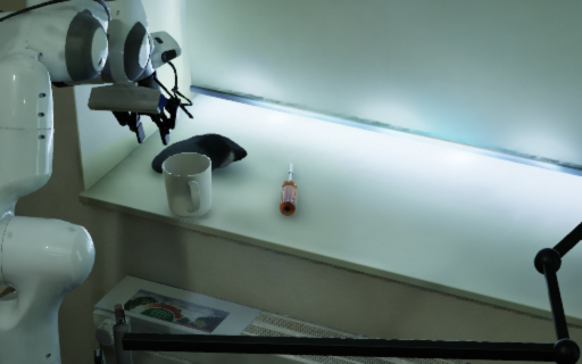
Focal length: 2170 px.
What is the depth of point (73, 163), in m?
4.19
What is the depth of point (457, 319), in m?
3.92
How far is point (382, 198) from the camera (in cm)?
414.5
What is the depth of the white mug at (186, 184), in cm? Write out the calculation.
Physical size ≈ 12.8 cm
Edge pixels: (186, 152), (186, 218)
Apparent size = 218 − 152 = 66 px
Distance from the camera = focal length × physical size / apparent size = 2170 × 12.8 / 66 = 420.8 cm
